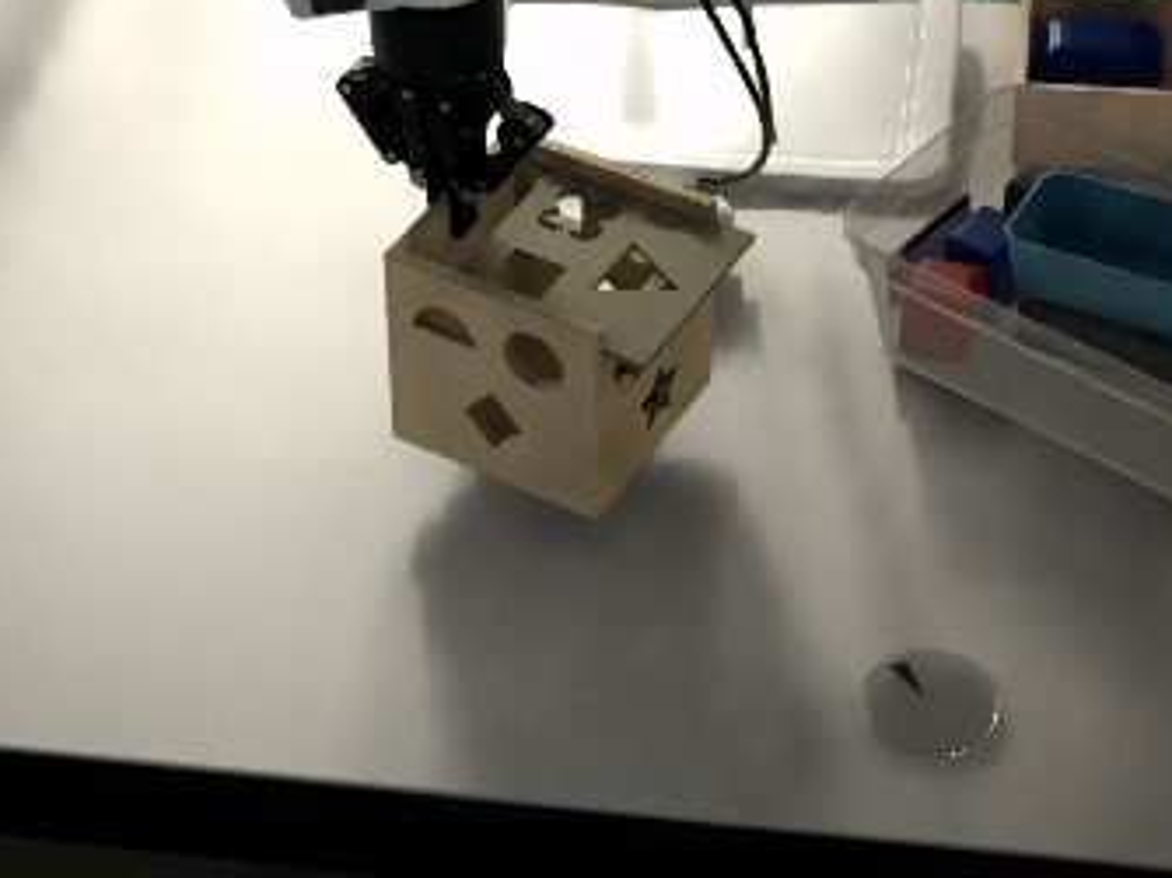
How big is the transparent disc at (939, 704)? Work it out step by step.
True size ≈ 7.4 cm
Edge pixels: (861, 704), (1000, 704)
Size in pixels = 1000 - 861 = 139 px
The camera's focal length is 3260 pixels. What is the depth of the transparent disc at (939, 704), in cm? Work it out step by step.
Distance = focal length * true size / size in pixels = 3260 * 7.4 / 139 = 173.6 cm
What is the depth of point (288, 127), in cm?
222.6
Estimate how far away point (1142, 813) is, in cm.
168.5
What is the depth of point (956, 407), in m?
1.944
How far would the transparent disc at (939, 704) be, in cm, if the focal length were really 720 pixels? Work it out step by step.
Distance = focal length * true size / size in pixels = 720 * 7.4 / 139 = 38.3 cm
